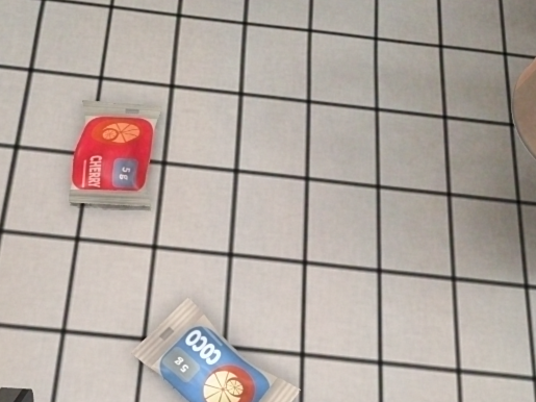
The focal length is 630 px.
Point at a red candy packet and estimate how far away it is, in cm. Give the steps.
Location: (121, 149)
Edges: (74, 149), (149, 158)
Size in pixels = √((149 − 74)² + (158 − 149)²) = 76 px
Real size ≈ 3.8 cm
Depth = focal length × real size ÷ size in pixels = 630 × 3.8 ÷ 76 = 31.5 cm
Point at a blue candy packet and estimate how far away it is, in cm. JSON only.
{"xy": [174, 349], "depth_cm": 29.5}
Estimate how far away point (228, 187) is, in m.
0.33
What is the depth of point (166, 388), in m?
0.29
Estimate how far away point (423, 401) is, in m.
0.30
